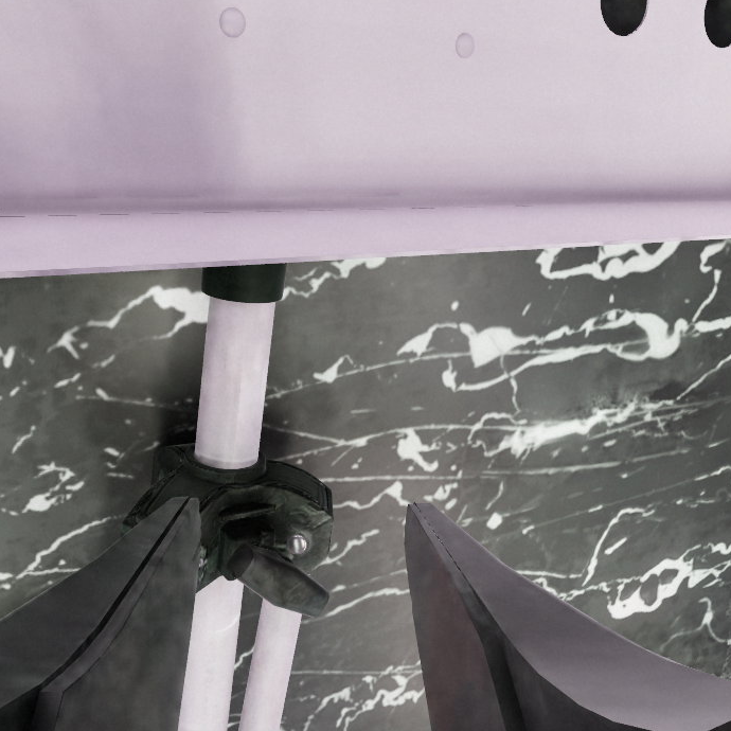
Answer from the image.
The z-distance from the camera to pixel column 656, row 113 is 24.3 cm.
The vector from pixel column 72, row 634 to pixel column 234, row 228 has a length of 9.8 cm.
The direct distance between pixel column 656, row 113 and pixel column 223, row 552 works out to 17.9 cm.
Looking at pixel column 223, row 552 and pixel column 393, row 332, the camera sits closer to pixel column 223, row 552.
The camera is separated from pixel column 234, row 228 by 16.6 cm.
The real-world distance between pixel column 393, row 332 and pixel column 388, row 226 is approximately 11.6 cm.
